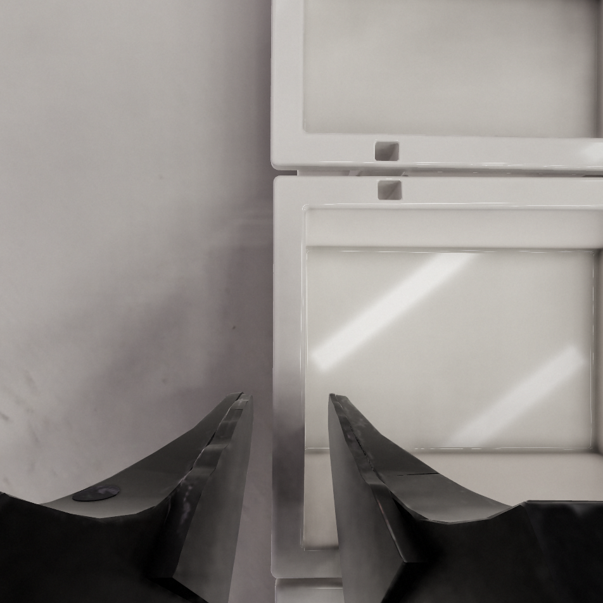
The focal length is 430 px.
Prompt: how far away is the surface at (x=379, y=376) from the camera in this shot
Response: 20.2 centimetres

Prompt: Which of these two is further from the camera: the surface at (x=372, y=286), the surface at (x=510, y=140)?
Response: The surface at (x=372, y=286)

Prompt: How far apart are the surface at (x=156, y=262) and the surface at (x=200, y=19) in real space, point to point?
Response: 11.7 centimetres

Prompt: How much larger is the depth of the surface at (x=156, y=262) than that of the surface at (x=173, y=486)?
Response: 13.0 centimetres

